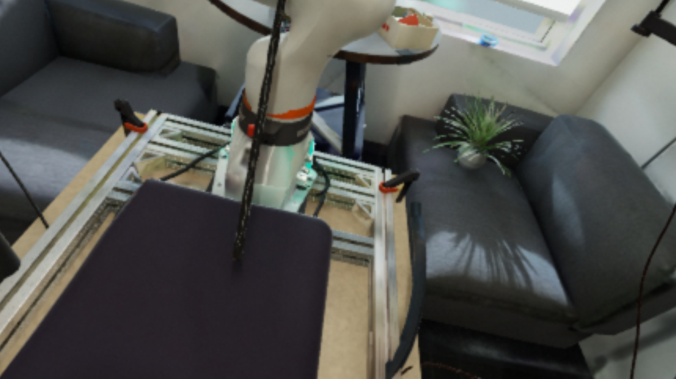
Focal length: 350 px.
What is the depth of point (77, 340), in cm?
31.8
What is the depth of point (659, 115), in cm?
159.6
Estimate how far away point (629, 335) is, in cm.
151.0
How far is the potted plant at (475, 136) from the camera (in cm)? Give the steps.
Physical size ≈ 32.0 cm
Edge pixels: (470, 169), (481, 104)
Size in pixels = sqrt((481 - 470)^2 + (169 - 104)^2) = 66 px
Depth = focal length * physical size / size in pixels = 350 * 32.0 / 66 = 169.7 cm
